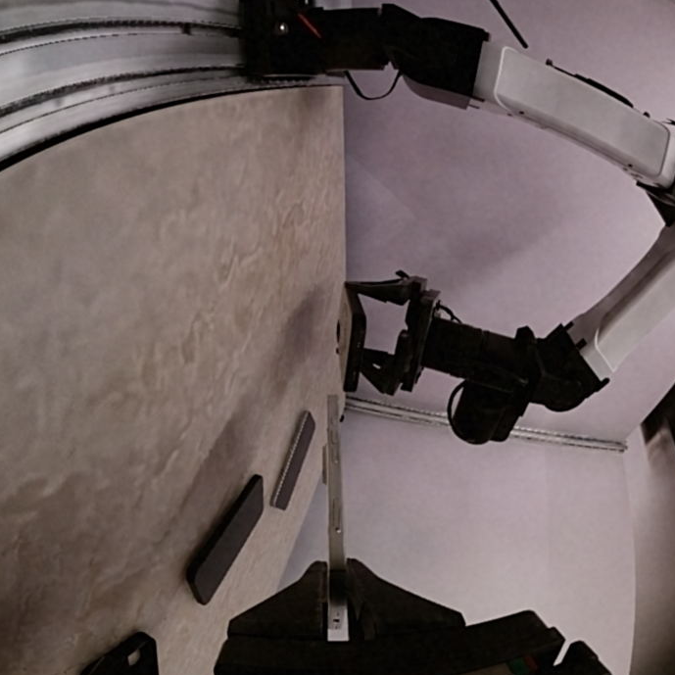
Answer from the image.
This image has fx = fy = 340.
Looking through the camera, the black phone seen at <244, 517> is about 30.5 cm away.
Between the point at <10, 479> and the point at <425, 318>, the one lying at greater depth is the point at <425, 318>.
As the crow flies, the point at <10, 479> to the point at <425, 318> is 33.1 cm.
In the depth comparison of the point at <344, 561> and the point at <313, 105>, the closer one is the point at <344, 561>.
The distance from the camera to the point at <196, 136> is 16.2 cm.
